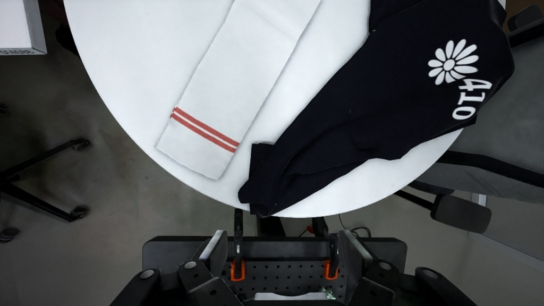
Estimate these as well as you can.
Q1. What advance is still needed to bring the fingertips level with the spot at (166, 39) in centimetres?
A1. 19.2

Q2. How much approach distance remains between the fingertips and the white towel at (197, 128) in centimetres?
A2. 20.4

Q3. How far forward of the tool tip is the spot at (295, 160), along the tool axis in centimetres?
A3. 20.1

Q4. whats the distance to the spot at (114, 103) from the gripper fingers
Use centimetres.
A4. 38.9

